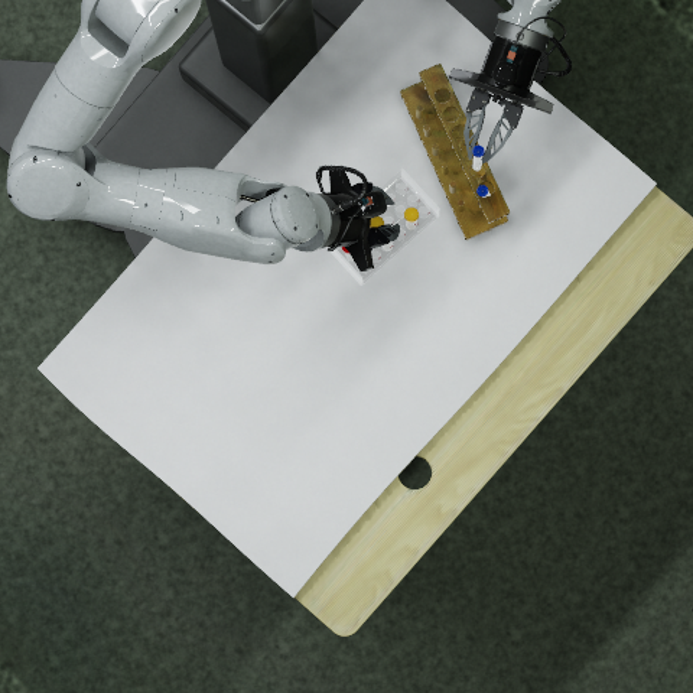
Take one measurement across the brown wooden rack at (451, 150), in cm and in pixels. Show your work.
Physical size ≈ 25.2 cm
Opposite edges: (419, 72), (490, 230)
Apparent size = √((490 - 419)² + (230 - 72)²) = 173 px
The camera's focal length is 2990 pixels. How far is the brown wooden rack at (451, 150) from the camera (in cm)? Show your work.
Distance from the camera = focal length × physical size / apparent size = 2990 × 25.2 / 173 = 435.5 cm
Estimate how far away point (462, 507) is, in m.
4.311
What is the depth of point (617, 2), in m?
4.981
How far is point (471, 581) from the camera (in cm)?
487.3
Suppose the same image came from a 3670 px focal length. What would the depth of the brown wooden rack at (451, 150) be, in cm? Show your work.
Distance from the camera = focal length × physical size / apparent size = 3670 × 25.2 / 173 = 534.6 cm
